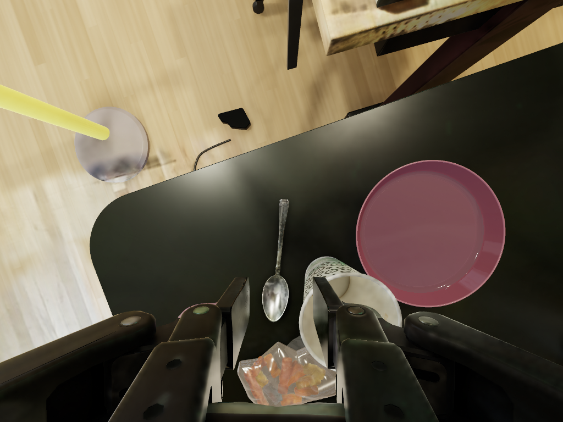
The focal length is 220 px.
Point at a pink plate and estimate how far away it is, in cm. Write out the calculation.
Pixel: (428, 242)
Opposite edges: (376, 184), (487, 280)
Span in pixels = √((487 − 376)² + (280 − 184)²) = 147 px
True span ≈ 18.6 cm
Distance from the camera = focal length × true span ÷ span in pixels = 220 × 18.6 ÷ 147 = 27.8 cm
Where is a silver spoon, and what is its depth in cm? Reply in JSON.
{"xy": [275, 311], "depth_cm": 29.5}
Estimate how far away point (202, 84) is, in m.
1.008
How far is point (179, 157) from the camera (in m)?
1.025
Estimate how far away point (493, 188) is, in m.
0.296
